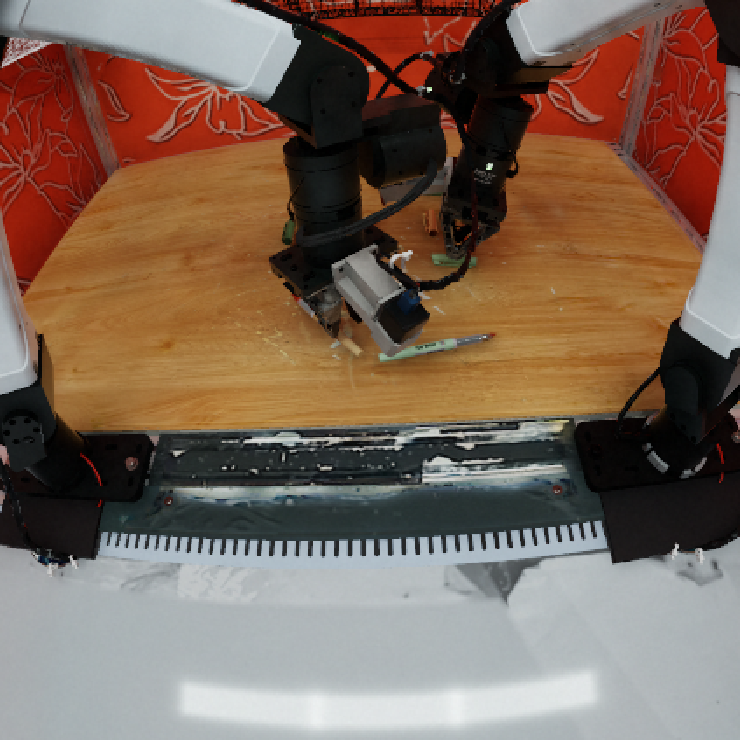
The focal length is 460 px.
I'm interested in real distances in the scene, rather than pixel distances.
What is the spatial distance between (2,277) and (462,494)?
0.393m

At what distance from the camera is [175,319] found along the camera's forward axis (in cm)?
54.0

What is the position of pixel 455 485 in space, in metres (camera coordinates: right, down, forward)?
(0.073, 0.098, 0.381)

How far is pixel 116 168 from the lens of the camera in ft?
2.996

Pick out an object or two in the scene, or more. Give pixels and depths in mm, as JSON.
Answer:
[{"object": "light green pen", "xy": [452, 345], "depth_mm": 470}]

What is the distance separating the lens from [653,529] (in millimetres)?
333

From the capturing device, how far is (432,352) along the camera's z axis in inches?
18.55

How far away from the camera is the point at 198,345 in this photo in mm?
507

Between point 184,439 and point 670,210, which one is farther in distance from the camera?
point 670,210

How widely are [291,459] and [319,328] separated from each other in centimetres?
16.2

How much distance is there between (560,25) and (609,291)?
0.349 meters

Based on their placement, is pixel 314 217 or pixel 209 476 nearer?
pixel 314 217

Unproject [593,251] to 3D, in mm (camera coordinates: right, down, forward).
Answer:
(311, -171, 583)

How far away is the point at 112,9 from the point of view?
0.170 metres

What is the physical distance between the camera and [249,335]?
511mm

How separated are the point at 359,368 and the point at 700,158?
74.9 cm

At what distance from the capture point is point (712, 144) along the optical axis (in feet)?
1.945

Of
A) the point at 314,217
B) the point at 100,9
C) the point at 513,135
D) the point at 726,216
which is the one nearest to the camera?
the point at 100,9
